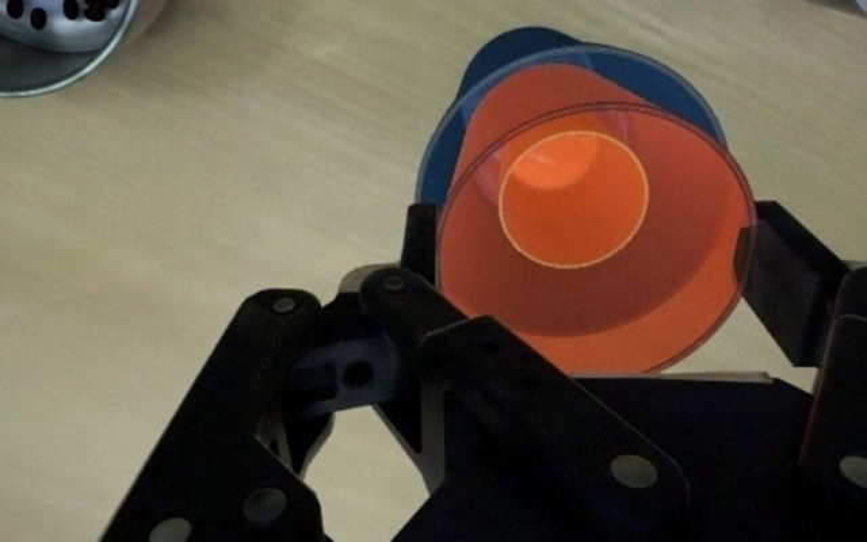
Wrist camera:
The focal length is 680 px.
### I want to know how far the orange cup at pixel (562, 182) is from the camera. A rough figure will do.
23 cm.

